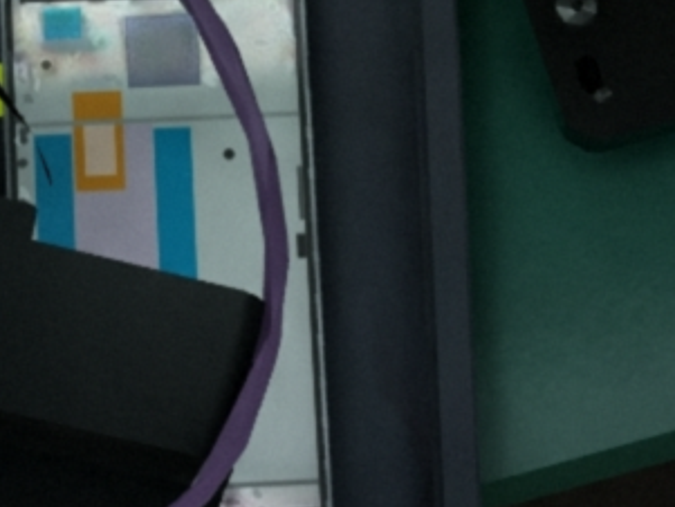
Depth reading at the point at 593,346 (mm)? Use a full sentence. The point at 593,346 has a depth from the camera of 1098 mm.
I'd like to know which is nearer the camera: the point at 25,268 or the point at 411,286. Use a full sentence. Comparing the point at 25,268 with the point at 411,286, the nearer to the camera is the point at 25,268.
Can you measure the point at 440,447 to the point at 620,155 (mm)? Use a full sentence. The segment joining the point at 440,447 and the point at 620,155 has a length of 94 mm.
